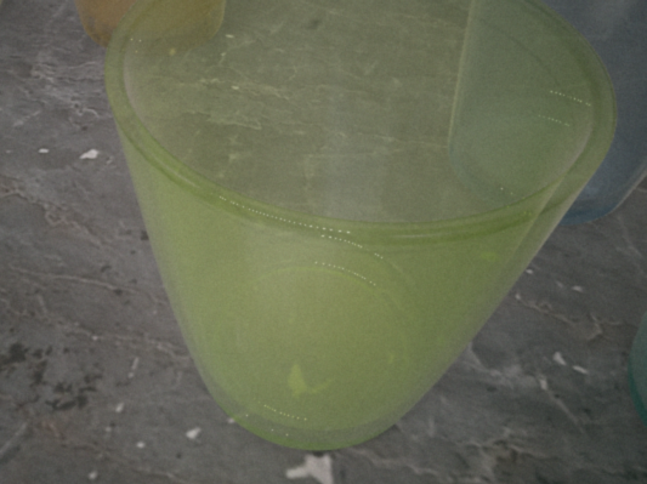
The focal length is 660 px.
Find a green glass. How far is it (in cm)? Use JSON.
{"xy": [409, 140], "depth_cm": 16.2}
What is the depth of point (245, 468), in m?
0.157
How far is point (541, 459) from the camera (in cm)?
16.2
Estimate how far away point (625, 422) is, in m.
0.169
